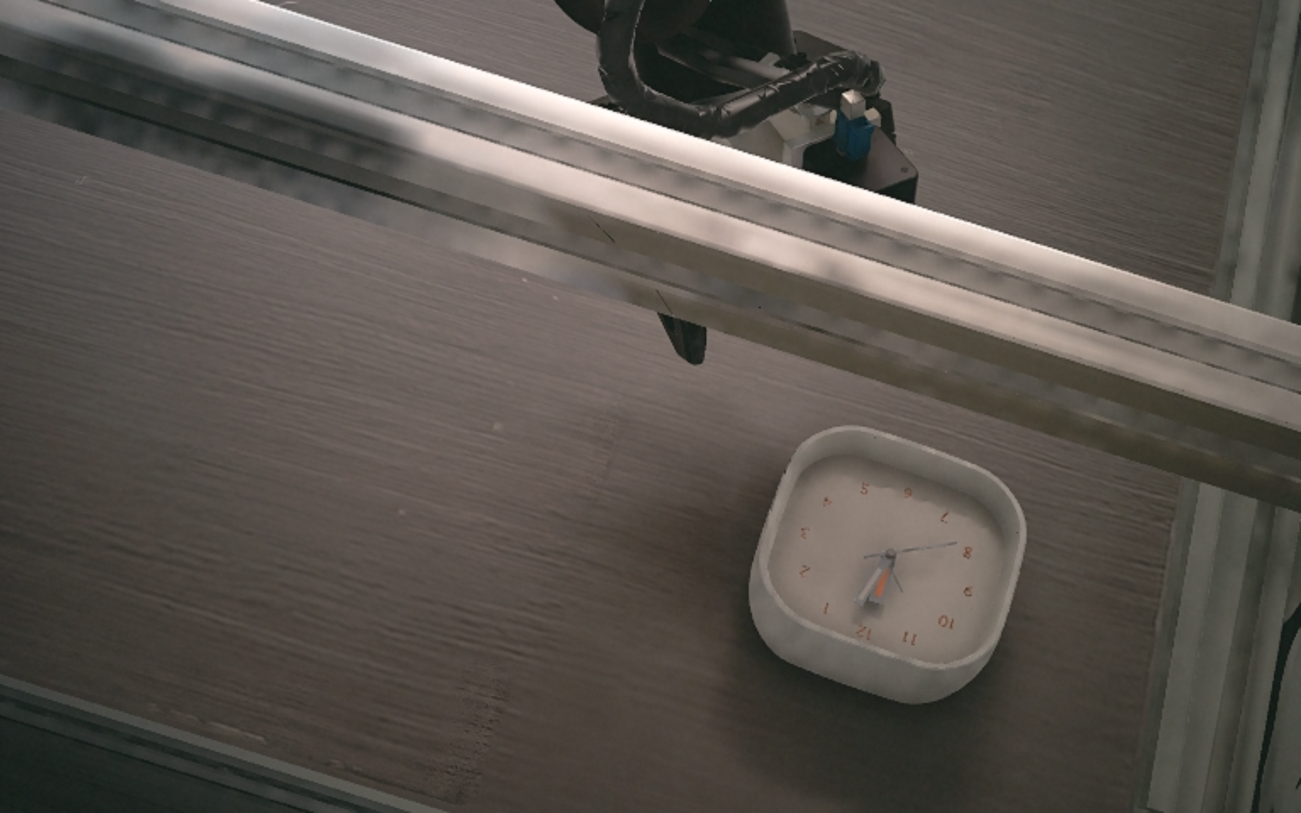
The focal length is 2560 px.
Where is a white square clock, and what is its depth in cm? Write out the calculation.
Position in the image: (847, 569)
Edge pixels: (764, 524), (1009, 606)
Apparent size = √((1009 - 764)² + (606 - 524)²) = 258 px
Real size ≈ 9.6 cm
Distance from the camera = focal length · real size / apparent size = 2560 · 9.6 / 258 = 95.3 cm
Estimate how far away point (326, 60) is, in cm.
57.5
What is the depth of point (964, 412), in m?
1.050
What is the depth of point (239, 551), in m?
0.967
